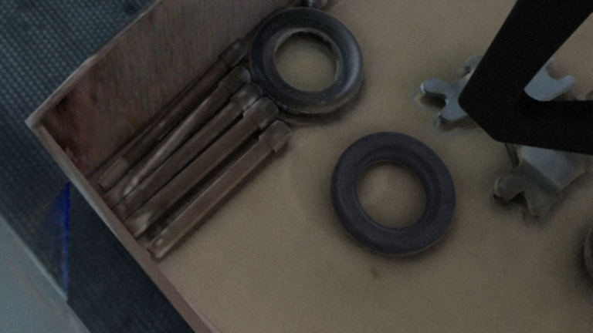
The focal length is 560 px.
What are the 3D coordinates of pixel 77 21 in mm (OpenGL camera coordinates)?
(-81, 54, -208)

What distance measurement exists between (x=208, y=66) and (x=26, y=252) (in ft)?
0.28

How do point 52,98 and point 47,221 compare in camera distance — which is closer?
point 52,98

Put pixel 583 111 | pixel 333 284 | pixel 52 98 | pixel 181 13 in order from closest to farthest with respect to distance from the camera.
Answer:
1. pixel 583 111
2. pixel 52 98
3. pixel 181 13
4. pixel 333 284

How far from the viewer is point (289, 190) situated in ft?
0.64

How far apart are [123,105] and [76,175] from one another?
0.04 m

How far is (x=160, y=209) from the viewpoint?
178 mm

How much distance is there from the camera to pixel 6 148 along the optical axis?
0.608 ft

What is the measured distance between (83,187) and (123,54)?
42 mm

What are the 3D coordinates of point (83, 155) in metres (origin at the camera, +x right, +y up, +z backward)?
(-0.064, 0.003, -0.168)

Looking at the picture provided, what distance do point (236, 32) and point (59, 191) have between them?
82 millimetres

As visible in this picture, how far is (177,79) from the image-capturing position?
188 millimetres

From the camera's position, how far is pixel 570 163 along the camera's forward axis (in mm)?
210

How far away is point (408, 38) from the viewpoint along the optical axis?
8.99 inches

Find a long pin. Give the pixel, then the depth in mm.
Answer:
(165, 148), 185 mm

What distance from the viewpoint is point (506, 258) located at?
0.653ft

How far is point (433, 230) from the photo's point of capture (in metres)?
0.19

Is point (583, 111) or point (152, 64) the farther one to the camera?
point (152, 64)
